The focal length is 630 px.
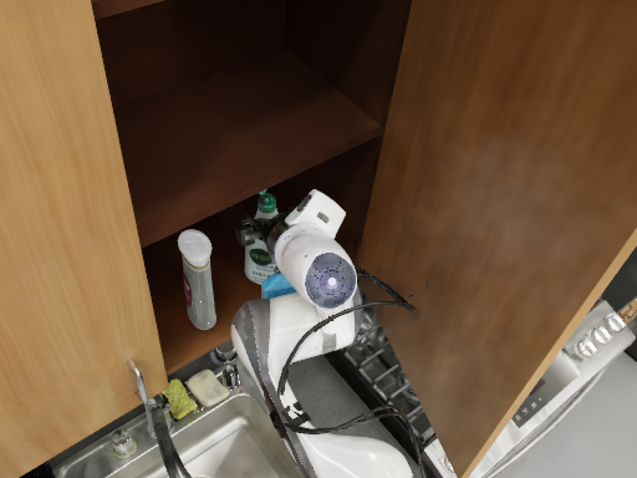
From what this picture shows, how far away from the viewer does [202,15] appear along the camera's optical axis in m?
1.01

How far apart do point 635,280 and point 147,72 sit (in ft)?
5.57

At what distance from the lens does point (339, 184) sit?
122.8 centimetres

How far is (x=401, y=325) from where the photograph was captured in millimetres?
1138

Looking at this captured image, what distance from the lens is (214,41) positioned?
105.8 cm

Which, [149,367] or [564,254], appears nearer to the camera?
[564,254]

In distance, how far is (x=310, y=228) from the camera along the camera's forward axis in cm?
90.7

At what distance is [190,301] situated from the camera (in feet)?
3.66

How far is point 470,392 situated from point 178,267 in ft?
2.06

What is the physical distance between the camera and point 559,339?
712 mm

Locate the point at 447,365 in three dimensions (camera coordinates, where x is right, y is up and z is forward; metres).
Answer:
(0.203, -0.200, 0.995)

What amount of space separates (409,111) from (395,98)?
0.161 ft

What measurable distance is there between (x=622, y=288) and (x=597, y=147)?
1.60 metres

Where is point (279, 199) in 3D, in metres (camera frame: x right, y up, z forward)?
(-0.088, 0.088, 1.408)

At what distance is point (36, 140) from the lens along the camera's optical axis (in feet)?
2.03

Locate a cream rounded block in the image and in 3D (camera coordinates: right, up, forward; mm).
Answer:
[207, 390], at (-287, -390, 1624)

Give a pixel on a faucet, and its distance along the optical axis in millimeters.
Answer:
(168,449), 1343 millimeters

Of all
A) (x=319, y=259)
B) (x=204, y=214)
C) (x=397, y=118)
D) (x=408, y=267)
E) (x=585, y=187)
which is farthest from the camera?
(x=408, y=267)

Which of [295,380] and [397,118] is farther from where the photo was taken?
[295,380]
